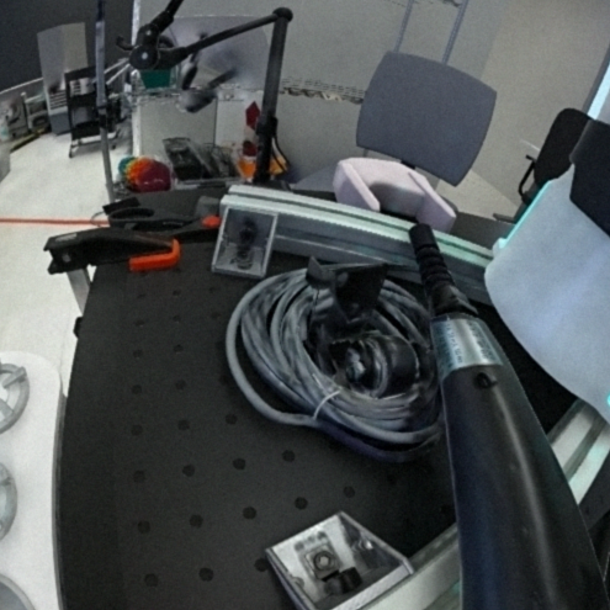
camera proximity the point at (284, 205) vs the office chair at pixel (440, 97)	The point at (284, 205).
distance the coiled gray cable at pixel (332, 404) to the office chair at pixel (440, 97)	123.8 centimetres.
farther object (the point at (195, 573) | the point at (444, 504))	The point at (444, 504).
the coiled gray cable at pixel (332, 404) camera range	15.9 centimetres.
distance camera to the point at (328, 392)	16.0 centimetres.
